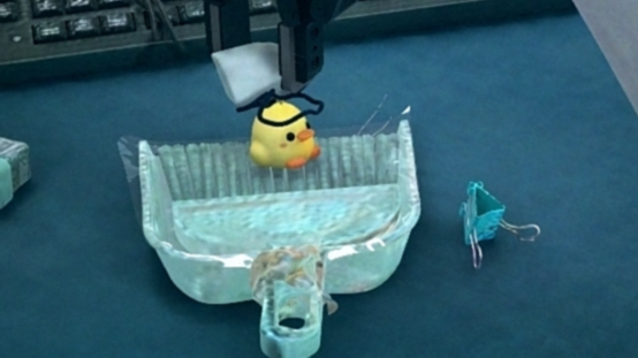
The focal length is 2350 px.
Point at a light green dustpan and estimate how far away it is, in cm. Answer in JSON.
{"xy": [324, 223], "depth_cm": 116.7}
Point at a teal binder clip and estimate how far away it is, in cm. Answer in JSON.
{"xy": [486, 223], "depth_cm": 118.1}
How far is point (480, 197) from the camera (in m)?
1.183
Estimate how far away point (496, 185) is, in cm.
123.4
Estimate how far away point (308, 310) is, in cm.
109.8
